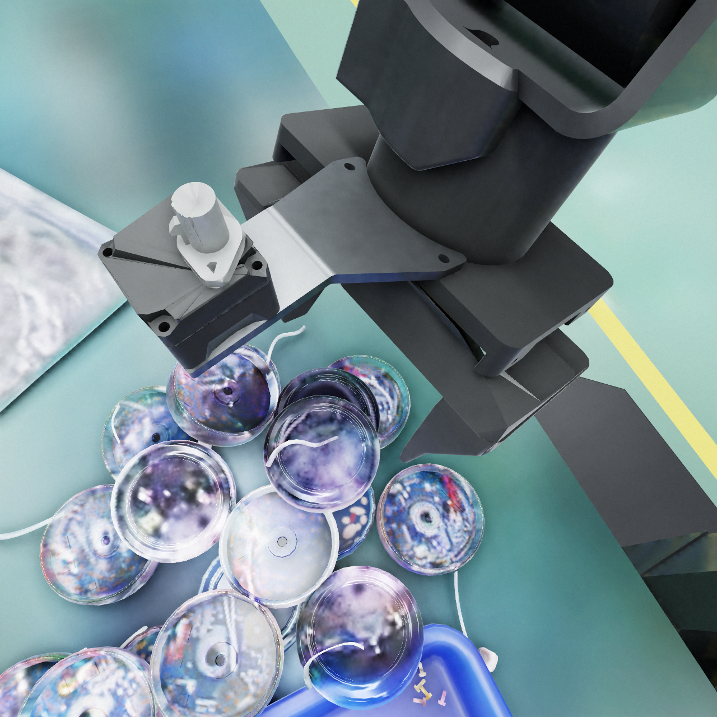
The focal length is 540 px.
Q1. What's the depth to point (289, 609)?
A1. 28.9 cm

Q2. Is it point (12, 592) or point (639, 527) that's closer to the camera?
A2. point (12, 592)

Q3. Checking: how far is point (458, 494) from my camera right now?
A3. 33.0 cm

Q4. Please tell me the depth of point (100, 37) as seen from the camera.
A4. 50.2 cm

Q5. the depth at point (122, 652)?
A5. 26.1 cm

Q6. For this image, determine the depth of point (92, 601).
A6. 28.3 cm

